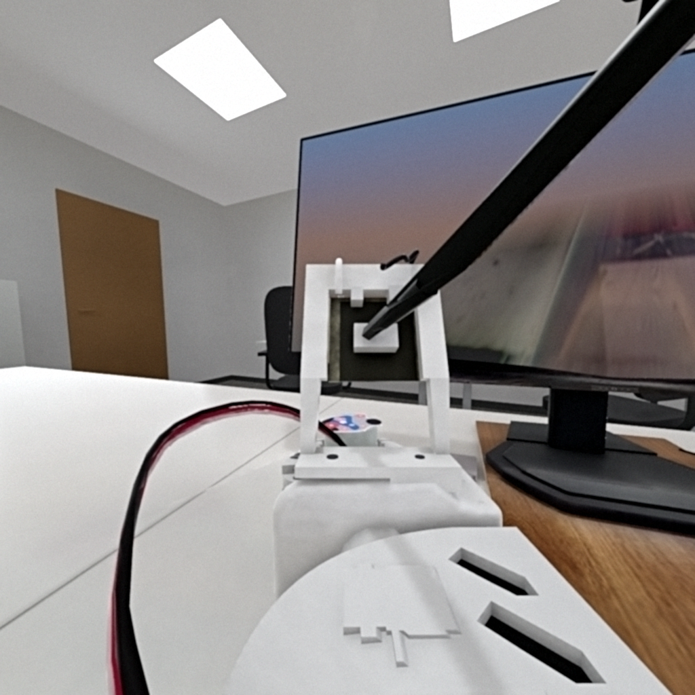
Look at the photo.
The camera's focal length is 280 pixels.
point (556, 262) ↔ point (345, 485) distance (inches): 12.9
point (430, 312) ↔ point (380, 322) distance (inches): 1.1
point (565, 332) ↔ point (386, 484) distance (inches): 11.8
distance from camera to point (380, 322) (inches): 3.1
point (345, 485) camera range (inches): 3.1
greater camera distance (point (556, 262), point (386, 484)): point (556, 262)
